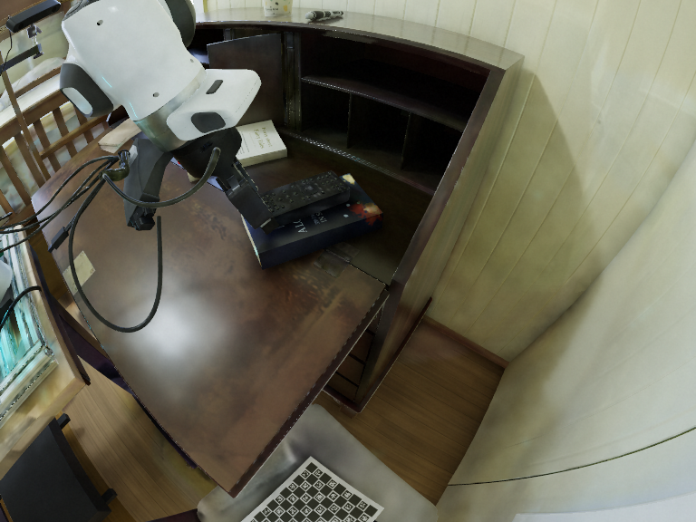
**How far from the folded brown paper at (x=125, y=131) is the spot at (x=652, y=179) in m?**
1.34m

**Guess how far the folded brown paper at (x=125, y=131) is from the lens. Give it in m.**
0.68m

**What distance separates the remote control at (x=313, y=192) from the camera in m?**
0.45m

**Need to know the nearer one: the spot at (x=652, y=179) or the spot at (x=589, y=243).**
the spot at (x=652, y=179)

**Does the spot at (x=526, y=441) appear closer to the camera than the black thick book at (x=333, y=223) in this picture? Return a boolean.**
false

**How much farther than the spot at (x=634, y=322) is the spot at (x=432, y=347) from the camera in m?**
0.81m

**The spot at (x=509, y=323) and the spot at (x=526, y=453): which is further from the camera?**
the spot at (x=509, y=323)

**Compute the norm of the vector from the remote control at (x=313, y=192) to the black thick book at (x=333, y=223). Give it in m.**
0.05m

